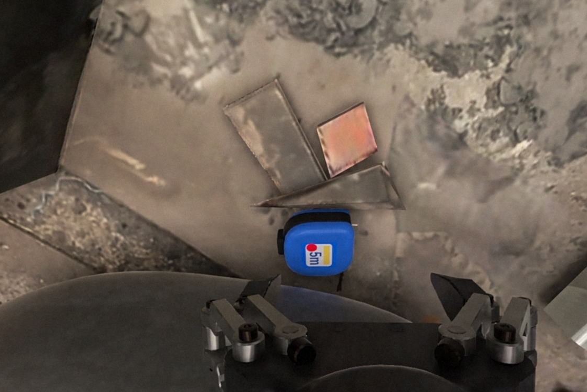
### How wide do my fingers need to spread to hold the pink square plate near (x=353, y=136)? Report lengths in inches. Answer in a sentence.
A grasp on the pink square plate near (x=353, y=136) requires a jaw opening of about 1.7 inches.

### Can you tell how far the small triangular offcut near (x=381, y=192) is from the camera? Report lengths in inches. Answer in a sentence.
In camera coordinates, the small triangular offcut near (x=381, y=192) has a depth of 12.8 inches.

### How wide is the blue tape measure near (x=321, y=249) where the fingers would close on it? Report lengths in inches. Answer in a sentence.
The estimated width of the blue tape measure near (x=321, y=249) is 2.6 inches.

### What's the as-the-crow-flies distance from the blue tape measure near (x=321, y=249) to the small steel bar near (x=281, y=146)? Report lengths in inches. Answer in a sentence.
The vector from the blue tape measure near (x=321, y=249) to the small steel bar near (x=281, y=146) has a length of 3.6 inches.

